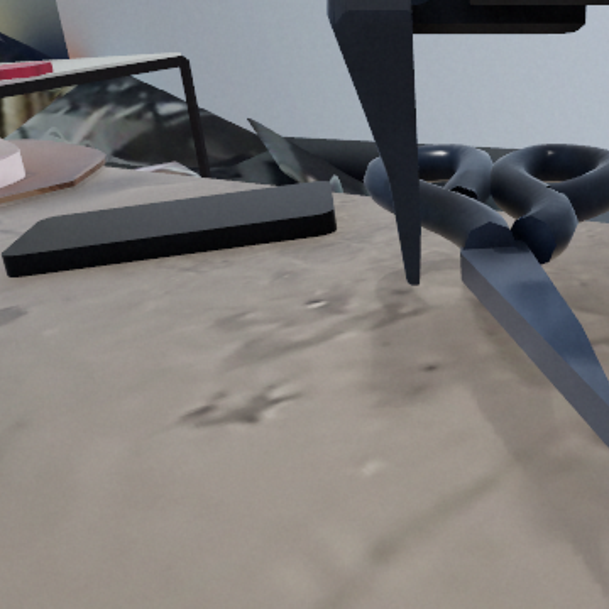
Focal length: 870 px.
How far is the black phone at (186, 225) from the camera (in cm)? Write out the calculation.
Real span ≈ 16.5 cm
Opposite edges: (3, 251), (333, 206)
Apparent span = √((333 − 3)² + (251 − 206)²) = 333 px
Depth = focal length × real span ÷ apparent span = 870 × 16.5 ÷ 333 = 43.1 cm
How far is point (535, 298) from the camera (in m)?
0.199
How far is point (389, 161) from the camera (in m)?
0.225
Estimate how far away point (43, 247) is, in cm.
42.8
